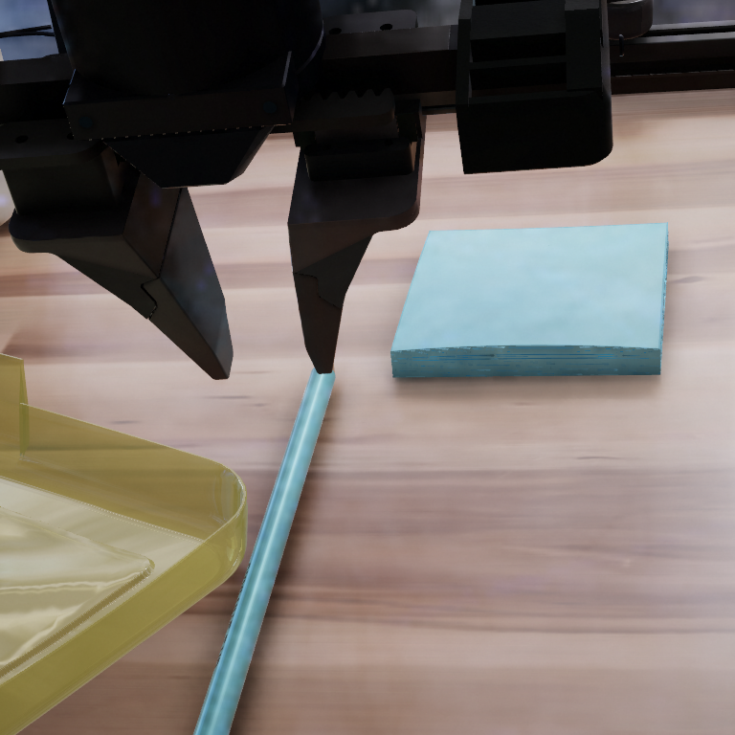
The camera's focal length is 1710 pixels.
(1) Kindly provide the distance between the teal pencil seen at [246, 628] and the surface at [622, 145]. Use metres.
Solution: 0.284 metres
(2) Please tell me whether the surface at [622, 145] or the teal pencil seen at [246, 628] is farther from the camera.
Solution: The surface at [622, 145]
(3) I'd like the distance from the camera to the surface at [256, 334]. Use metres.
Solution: 0.522 metres
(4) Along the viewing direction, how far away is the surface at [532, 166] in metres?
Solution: 0.363 metres
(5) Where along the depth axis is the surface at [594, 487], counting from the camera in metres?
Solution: 0.432 metres
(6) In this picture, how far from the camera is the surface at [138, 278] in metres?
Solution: 0.399 metres
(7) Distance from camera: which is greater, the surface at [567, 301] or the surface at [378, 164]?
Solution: The surface at [567, 301]
